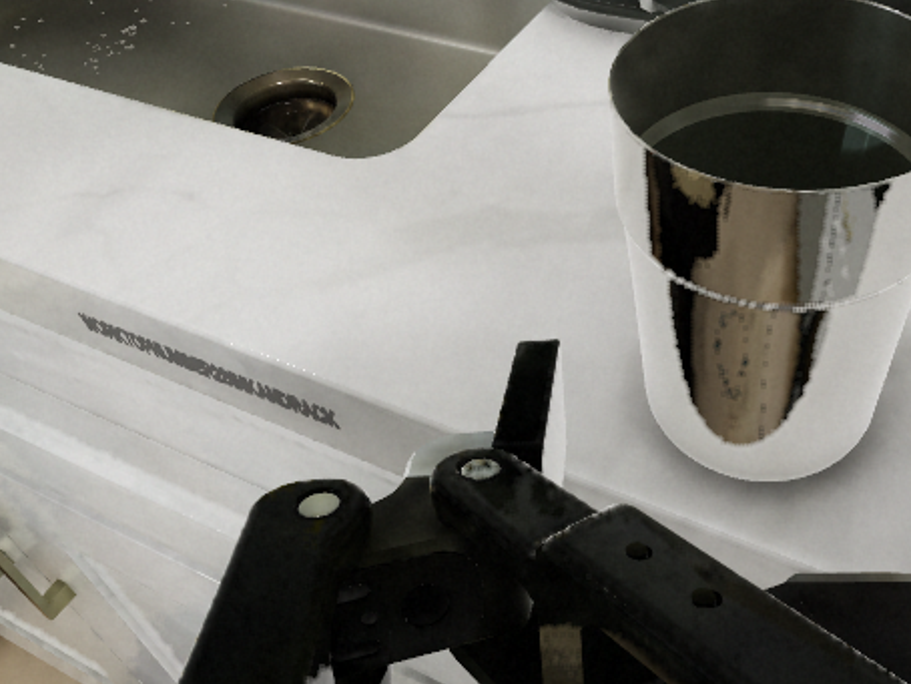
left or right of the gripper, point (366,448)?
Left.
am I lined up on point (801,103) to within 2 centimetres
No.
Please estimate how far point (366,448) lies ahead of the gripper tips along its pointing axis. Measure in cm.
7.9 centimetres.
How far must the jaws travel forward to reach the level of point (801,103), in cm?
6.1 centimetres.
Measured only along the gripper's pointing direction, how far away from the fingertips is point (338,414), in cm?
7.6 centimetres.
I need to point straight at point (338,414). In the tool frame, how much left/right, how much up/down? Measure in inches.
4.4 inches left and 2.2 inches down.
